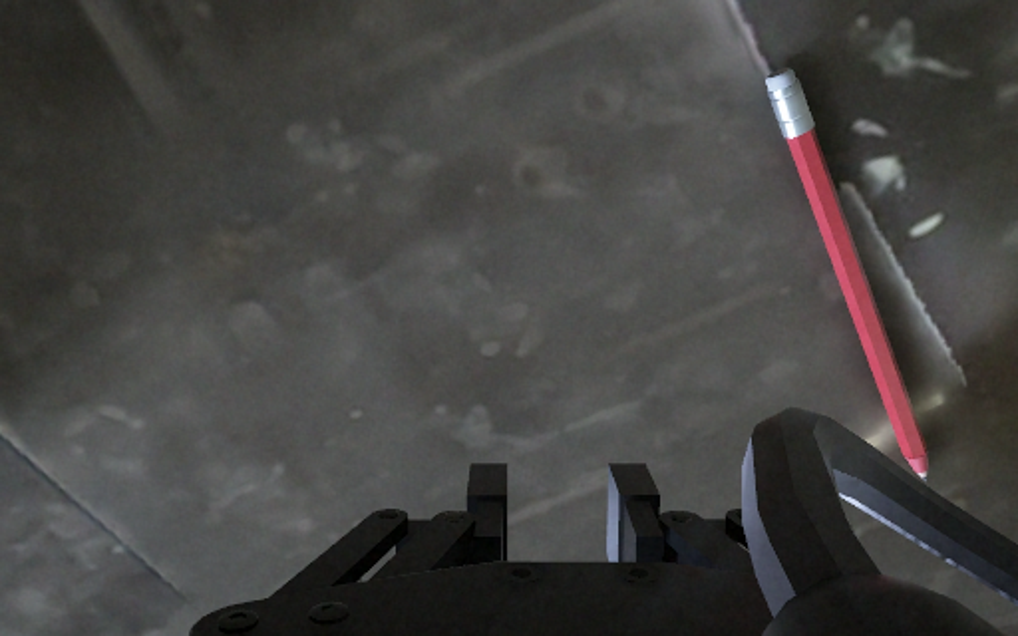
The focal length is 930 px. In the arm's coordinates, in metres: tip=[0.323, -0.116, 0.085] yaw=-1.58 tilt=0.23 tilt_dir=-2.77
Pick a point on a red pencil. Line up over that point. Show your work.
Red pencil: at (893, 382)
Where the gripper would land: (517, 343)
Error right in the picture ≈ 0.103 m
Error up in the picture ≈ -0.013 m
Picture right, in the arm's axes = (cos(yaw), sin(yaw)) = (cos(-1.58), sin(-1.58)) = (-0.009, -1.000)
Picture up, in the arm's axes = (-sin(yaw), cos(yaw)) = (1.000, -0.009)
Move = error right * picture right + error up * picture up = 0.103 * (-0.009, -1.000) + (-0.013) * (1.000, -0.009) = (-0.014, -0.103) m
Goal = tip + move = (0.323, -0.116) + (-0.014, -0.103) = (0.309, -0.219) m
Length of the move = sqrt((-0.014)^2 + (-0.103)^2) = 0.104 m
Lined up to begin with (within 0.02 m)? 0.104 >= 0.02, so no
